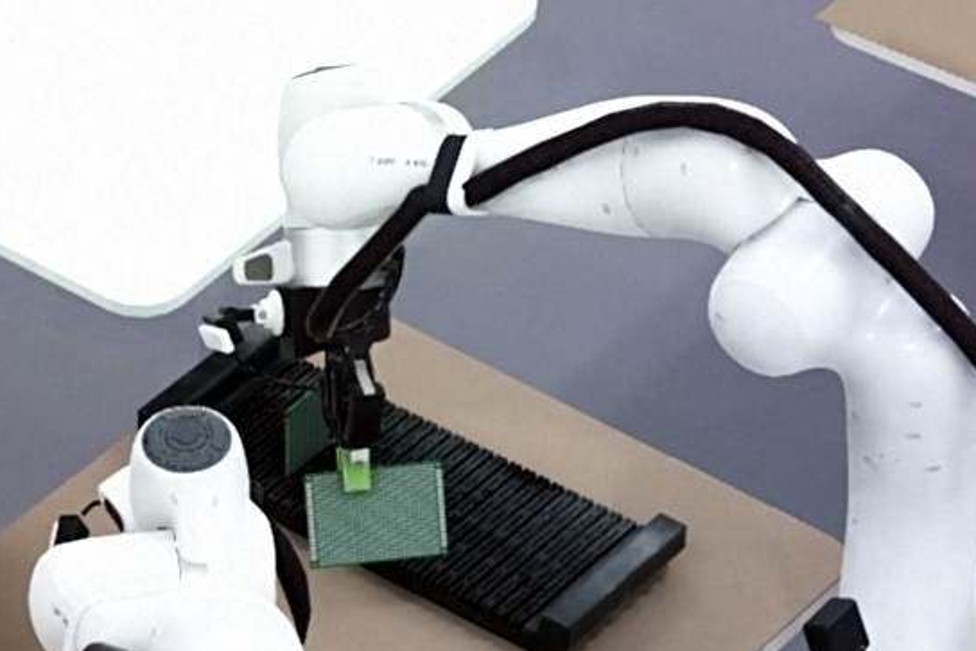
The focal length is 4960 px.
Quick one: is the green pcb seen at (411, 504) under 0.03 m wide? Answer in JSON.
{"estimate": false}

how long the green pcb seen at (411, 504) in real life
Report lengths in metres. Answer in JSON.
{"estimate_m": 0.12}

